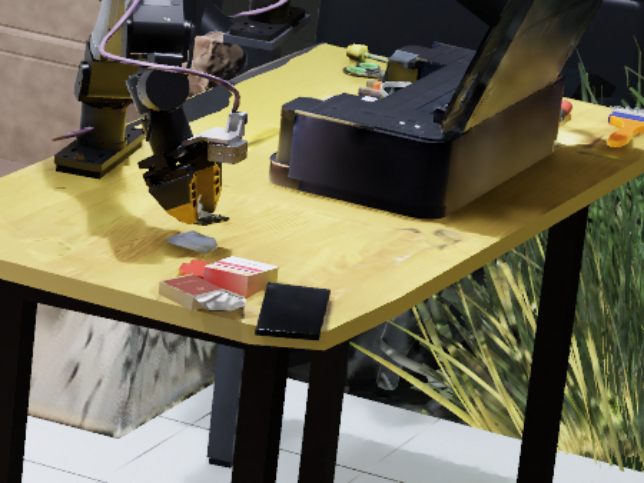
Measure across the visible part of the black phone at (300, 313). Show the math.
Physical size ≈ 7.9 cm
Opposite edges: (260, 308), (324, 316)
Apparent size = sqrt((324 - 260)^2 + (316 - 308)^2) = 64 px
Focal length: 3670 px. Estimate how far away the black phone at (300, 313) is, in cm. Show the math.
Depth = focal length * physical size / apparent size = 3670 * 7.9 / 64 = 453.0 cm
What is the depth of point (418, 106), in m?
5.031
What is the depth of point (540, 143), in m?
5.224
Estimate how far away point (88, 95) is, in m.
4.972
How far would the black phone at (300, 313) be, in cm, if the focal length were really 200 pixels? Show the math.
Depth = focal length * physical size / apparent size = 200 * 7.9 / 64 = 24.7 cm
